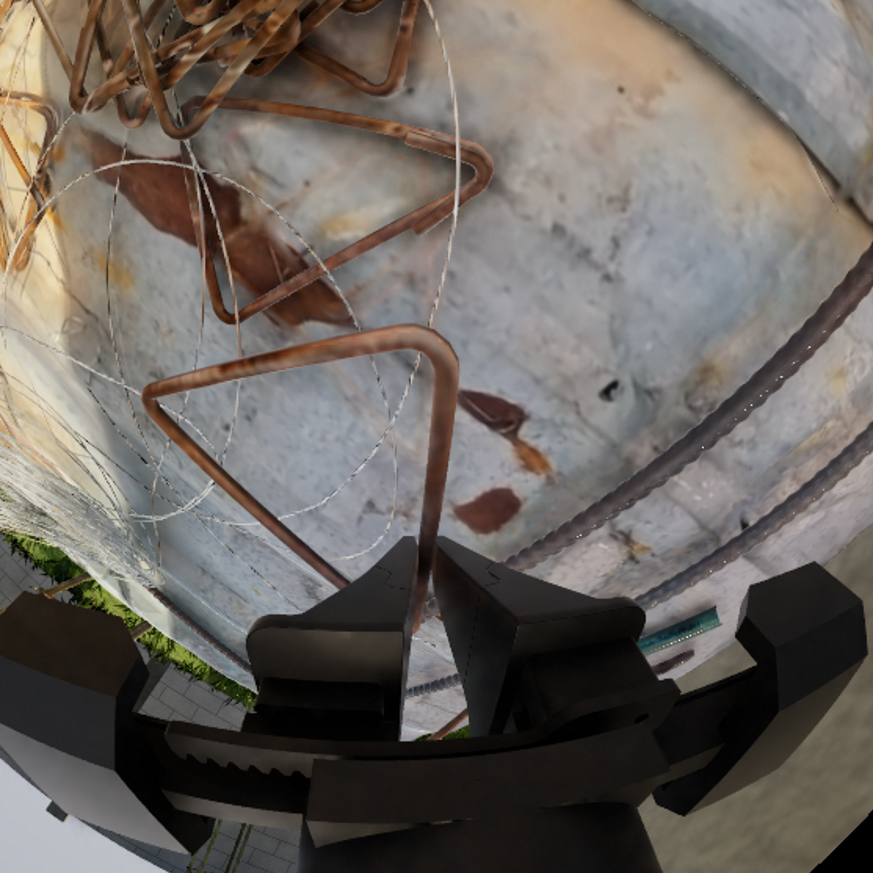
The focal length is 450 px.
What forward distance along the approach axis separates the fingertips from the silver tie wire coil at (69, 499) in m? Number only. 0.110
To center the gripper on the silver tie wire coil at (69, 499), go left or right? left
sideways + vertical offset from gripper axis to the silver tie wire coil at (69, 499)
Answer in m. left: 0.237, then down: 0.058
